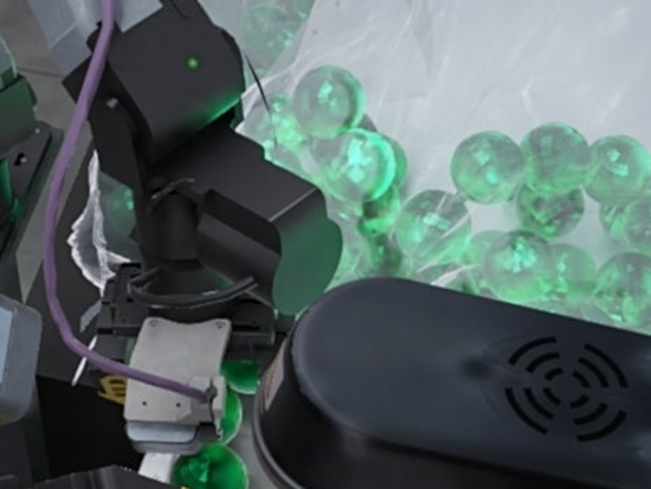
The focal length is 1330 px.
- Tell me: pixel <251, 381> or pixel <46, 473>, which is nearer the camera?
- It's pixel <251, 381>.
- How long would a straight line from pixel <133, 193> to pixel <46, 473> be?
- roughly 66.5 centimeters
- Estimate the true distance between pixel <354, 378> and pixel <46, 90>.
- They're about 171.6 centimeters apart.
- distance from pixel <83, 196> to pixel <251, 381>?
- It's about 58.7 centimeters.
- Which one is more in the foreground, pixel <83, 196> or pixel <46, 90>?
- Pixel <83, 196> is nearer.
